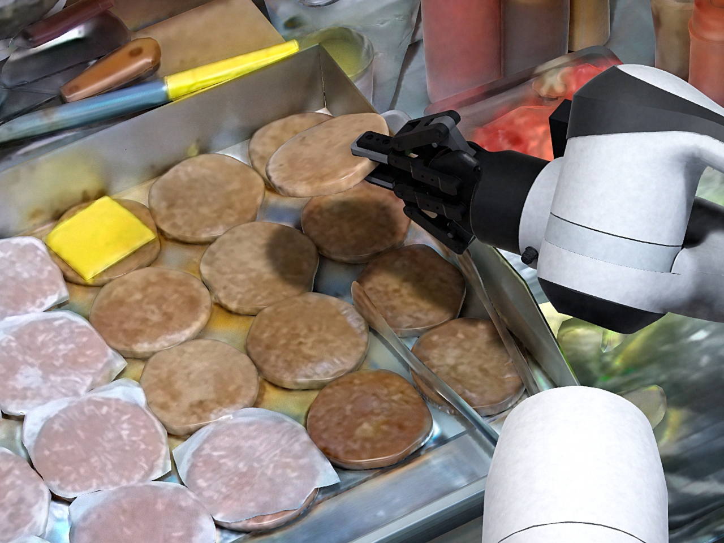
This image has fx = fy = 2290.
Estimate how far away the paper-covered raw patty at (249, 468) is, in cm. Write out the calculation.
True span ≈ 10.7 cm
Opposite edges: (200, 500), (307, 431)
Apparent span = √((307 - 200)² + (500 - 431)²) = 127 px
Distance = focal length × true span / apparent span = 2290 × 10.7 / 127 = 192.9 cm
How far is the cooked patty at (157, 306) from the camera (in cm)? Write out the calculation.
True span ≈ 10.1 cm
Opposite edges: (98, 332), (205, 286)
Apparent span = √((205 - 98)² + (332 - 286)²) = 116 px
Distance = focal length × true span / apparent span = 2290 × 10.1 / 116 = 199.4 cm
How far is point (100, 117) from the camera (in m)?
2.09
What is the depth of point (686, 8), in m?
2.23
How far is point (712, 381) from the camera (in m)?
2.07
